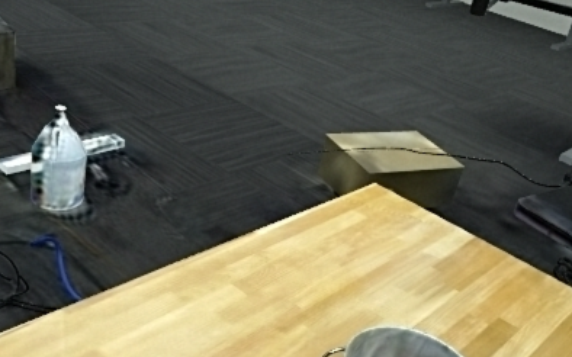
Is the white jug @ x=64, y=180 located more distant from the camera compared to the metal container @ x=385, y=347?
yes
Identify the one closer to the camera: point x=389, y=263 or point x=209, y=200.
point x=389, y=263
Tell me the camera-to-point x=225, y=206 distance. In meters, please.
around 2.388 metres
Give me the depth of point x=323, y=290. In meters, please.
around 0.761 metres
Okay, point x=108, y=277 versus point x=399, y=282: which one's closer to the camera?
point x=399, y=282
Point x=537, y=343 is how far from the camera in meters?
around 0.750 metres
